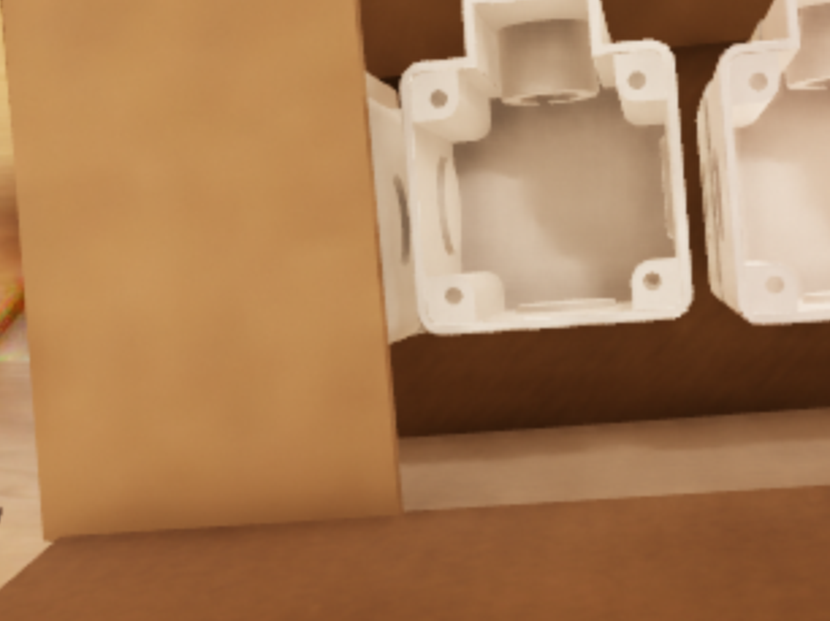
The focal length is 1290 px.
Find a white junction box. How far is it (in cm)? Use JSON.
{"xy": [530, 207], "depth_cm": 31.2}
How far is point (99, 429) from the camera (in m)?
0.255
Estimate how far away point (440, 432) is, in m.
0.372
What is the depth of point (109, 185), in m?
0.254
